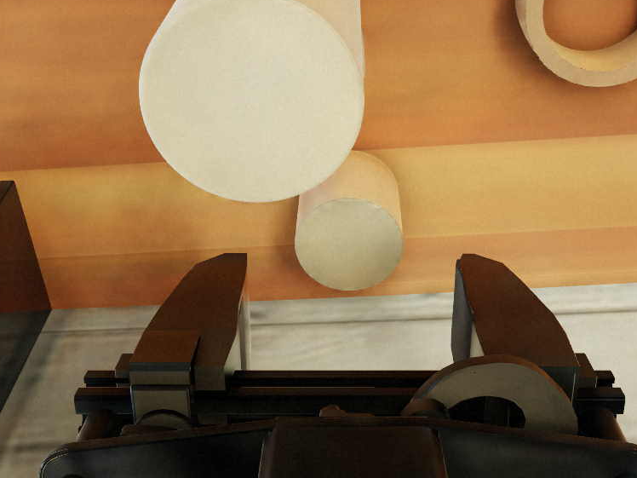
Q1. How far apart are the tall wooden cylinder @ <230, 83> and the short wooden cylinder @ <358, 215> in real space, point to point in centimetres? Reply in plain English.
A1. About 11.6 cm.

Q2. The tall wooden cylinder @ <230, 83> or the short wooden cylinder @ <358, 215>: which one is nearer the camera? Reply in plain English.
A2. It's the tall wooden cylinder.

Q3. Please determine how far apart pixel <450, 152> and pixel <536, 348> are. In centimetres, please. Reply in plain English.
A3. roughly 10.2 cm

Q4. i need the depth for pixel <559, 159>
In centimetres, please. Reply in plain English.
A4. I'd estimate 24.8 cm.

